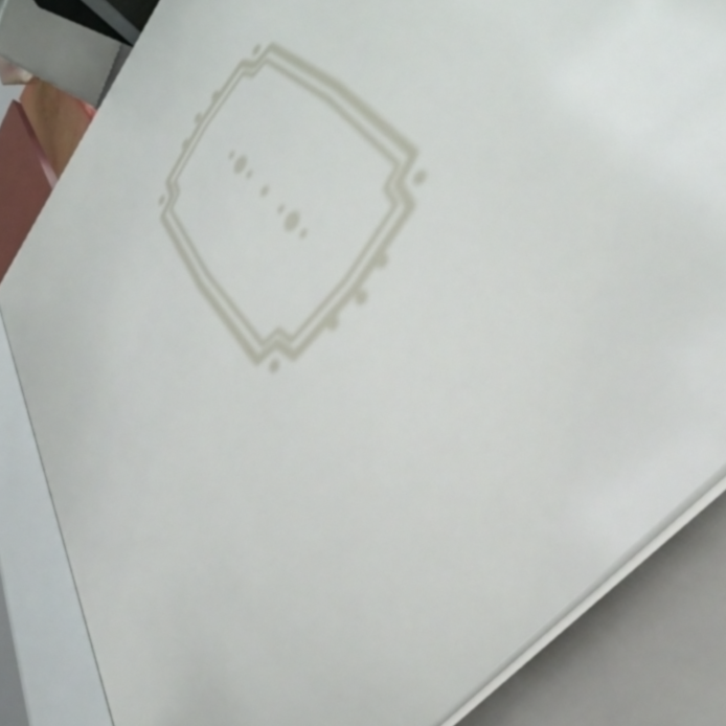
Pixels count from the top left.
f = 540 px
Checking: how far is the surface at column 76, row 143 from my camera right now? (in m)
1.085 m.
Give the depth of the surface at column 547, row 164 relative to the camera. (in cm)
7.8 cm.
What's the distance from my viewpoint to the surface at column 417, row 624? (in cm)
7.4 cm.
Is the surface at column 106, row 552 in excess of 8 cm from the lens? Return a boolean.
True
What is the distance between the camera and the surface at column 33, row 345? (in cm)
16.9 cm.
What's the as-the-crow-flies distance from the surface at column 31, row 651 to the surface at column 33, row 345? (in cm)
8.6 cm.
